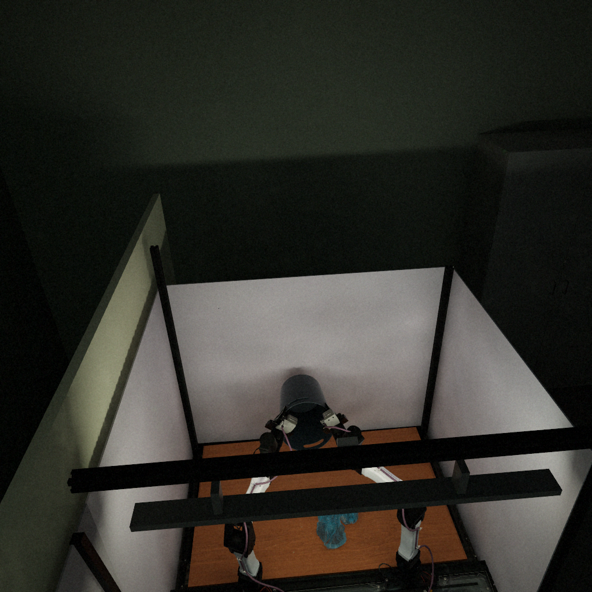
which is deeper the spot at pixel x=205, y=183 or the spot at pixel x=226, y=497 The spot at pixel x=205, y=183.
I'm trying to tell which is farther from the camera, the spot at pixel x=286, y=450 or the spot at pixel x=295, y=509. The spot at pixel x=286, y=450.
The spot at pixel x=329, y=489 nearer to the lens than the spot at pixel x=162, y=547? Yep.
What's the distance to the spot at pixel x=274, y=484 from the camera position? 7.5 feet.
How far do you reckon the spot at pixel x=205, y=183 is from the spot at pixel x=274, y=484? 6.5 feet.
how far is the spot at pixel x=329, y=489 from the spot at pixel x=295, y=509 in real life 0.3 feet.
